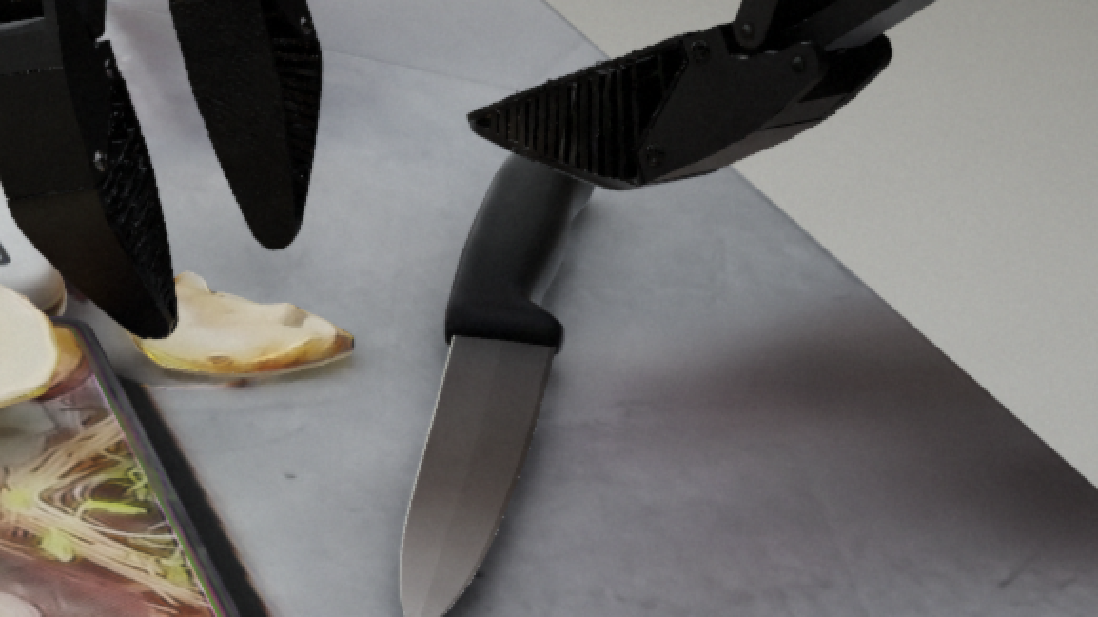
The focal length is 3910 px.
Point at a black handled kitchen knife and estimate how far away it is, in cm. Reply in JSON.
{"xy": [501, 433], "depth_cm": 96.2}
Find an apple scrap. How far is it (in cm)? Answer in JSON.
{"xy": [221, 332], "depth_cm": 101.6}
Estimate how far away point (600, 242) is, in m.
1.10
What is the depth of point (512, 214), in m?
1.06
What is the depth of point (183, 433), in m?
0.97
